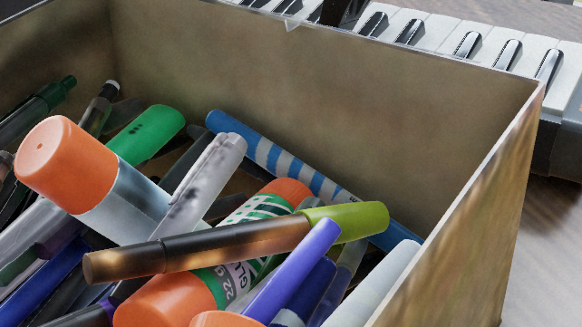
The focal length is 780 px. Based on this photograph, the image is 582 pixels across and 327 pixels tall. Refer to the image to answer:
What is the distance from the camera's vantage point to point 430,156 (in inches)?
11.79

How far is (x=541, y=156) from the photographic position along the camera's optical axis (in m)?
0.39

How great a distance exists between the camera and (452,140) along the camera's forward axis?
29.1 cm

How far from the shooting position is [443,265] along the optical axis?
0.699 ft

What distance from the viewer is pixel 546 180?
404mm

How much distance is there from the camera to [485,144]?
0.28m

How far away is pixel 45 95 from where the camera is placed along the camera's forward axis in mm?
319

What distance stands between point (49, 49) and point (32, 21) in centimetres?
1.6

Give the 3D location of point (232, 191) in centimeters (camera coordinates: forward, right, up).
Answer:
(36.8, -2.8, -1.3)

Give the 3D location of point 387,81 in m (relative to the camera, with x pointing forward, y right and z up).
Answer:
(0.293, 0.036, 0.030)

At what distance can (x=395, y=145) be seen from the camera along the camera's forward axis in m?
0.30

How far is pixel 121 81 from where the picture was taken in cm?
36.9

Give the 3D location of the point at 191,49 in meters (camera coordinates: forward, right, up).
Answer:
(0.335, -0.042, 0.048)
